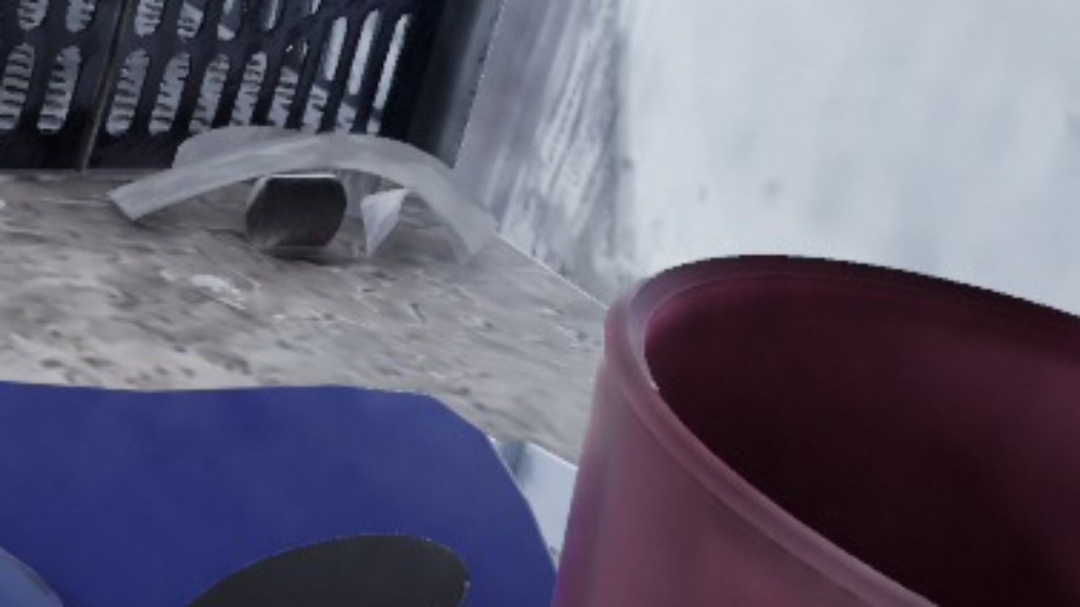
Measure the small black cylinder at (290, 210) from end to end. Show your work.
True size ≈ 3.0 cm
Edges: (247, 210), (345, 210)
Size in pixels = 345 − 247 = 98 px
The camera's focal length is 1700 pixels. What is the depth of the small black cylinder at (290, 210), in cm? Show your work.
Distance from the camera = focal length × true size ÷ size in pixels = 1700 × 3.0 ÷ 98 = 52.0 cm
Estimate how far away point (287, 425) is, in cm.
29.4
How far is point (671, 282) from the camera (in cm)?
15.1
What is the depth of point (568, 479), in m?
0.357
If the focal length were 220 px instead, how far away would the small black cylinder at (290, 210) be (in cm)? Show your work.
Distance from the camera = focal length × true size ÷ size in pixels = 220 × 3.0 ÷ 98 = 6.7 cm
